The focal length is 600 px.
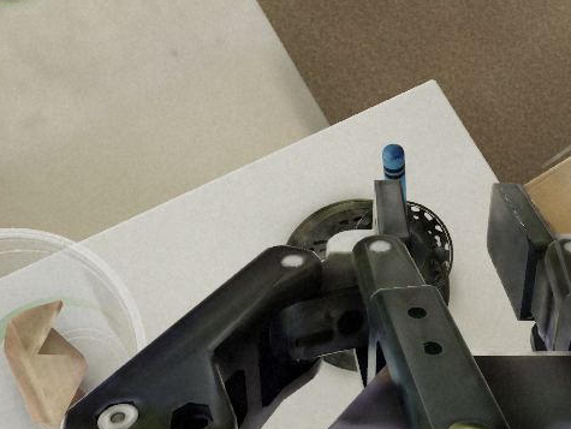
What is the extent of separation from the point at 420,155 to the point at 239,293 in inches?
10.20

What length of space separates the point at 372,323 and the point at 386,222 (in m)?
0.040

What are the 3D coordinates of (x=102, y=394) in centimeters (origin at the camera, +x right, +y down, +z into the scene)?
(-2.6, 2.6, 8.8)

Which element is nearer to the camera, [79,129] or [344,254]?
[344,254]

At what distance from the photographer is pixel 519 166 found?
1539 millimetres

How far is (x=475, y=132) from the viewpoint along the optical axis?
1.556m

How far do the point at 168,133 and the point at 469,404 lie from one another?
0.517 metres

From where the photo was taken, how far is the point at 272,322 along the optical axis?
0.124 metres

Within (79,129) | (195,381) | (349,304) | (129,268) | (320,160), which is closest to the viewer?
(195,381)

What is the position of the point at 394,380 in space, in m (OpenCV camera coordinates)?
(0.016, 0.024, 0.087)

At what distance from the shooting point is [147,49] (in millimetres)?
589

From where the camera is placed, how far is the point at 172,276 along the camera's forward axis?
31.9 centimetres

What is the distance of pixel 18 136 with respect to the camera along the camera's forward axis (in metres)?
0.556

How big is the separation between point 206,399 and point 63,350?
21.0cm

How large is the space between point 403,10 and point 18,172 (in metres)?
1.346

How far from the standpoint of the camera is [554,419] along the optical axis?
3.22 inches

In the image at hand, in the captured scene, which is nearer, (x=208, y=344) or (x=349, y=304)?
(x=208, y=344)

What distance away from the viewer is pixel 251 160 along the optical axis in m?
0.566

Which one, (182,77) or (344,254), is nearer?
(344,254)

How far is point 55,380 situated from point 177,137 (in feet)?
1.084

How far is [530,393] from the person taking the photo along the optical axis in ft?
0.286

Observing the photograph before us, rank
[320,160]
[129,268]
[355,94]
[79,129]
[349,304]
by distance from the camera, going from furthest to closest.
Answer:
1. [355,94]
2. [79,129]
3. [320,160]
4. [129,268]
5. [349,304]

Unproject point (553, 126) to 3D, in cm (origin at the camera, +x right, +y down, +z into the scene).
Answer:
(73.8, -24.2, 158.0)
